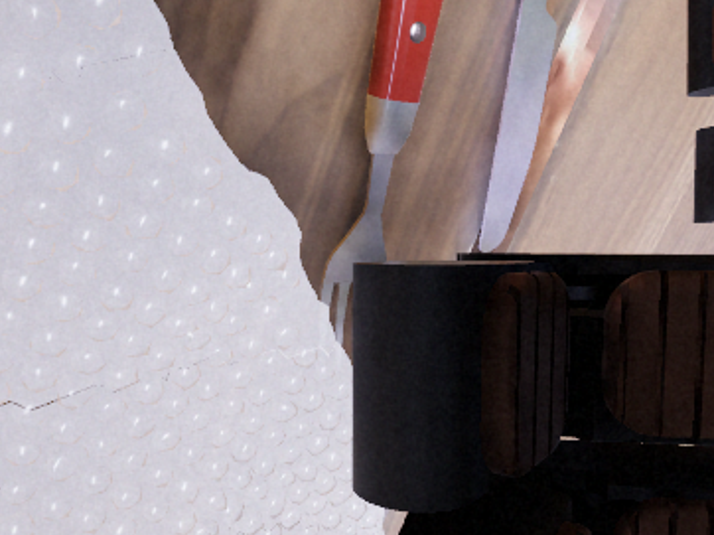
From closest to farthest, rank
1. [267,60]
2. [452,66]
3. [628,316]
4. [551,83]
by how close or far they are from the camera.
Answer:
[628,316] < [267,60] < [452,66] < [551,83]

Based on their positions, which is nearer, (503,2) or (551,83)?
(503,2)

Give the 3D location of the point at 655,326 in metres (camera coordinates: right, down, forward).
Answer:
(0.031, 0.006, 0.062)

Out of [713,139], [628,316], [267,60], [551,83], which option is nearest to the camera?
[628,316]

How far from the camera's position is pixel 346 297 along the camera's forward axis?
19.0 centimetres

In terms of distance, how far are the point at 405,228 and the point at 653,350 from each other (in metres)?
0.135

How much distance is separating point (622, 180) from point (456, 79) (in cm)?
9.8

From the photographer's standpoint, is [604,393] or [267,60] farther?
[267,60]

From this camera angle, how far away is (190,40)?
5.55 inches

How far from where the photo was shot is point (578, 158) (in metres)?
0.222

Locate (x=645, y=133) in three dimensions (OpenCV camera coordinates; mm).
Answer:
(112, -52, 236)

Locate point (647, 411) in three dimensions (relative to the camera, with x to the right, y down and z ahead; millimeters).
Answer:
(31, 15, 62)

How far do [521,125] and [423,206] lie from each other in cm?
4.1

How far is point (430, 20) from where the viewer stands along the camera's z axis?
6.19 inches

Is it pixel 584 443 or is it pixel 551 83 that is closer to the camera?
pixel 584 443

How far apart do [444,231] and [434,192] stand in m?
0.016

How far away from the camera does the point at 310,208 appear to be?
0.174 metres

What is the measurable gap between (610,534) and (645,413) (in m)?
0.015

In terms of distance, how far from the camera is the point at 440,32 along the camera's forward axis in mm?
173

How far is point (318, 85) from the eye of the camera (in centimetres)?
16.1

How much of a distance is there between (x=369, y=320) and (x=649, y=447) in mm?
50

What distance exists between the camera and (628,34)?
0.688 ft

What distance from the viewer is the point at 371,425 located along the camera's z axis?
0.157 ft
